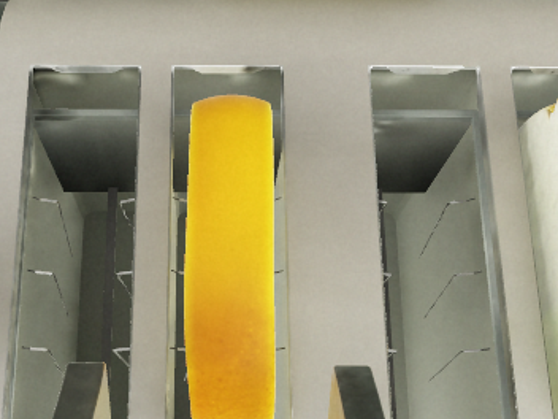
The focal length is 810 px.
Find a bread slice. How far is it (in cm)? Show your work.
Position in the image: (227, 194)
Edges: (184, 274), (274, 274)
Span in pixels = 274 − 184 = 90 px
True span ≈ 2.1 cm
Depth = focal length × true span ÷ span in pixels = 810 × 2.1 ÷ 90 = 18.9 cm
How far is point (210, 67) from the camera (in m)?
0.27
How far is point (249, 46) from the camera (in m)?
0.27
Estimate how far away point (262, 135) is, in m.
0.20
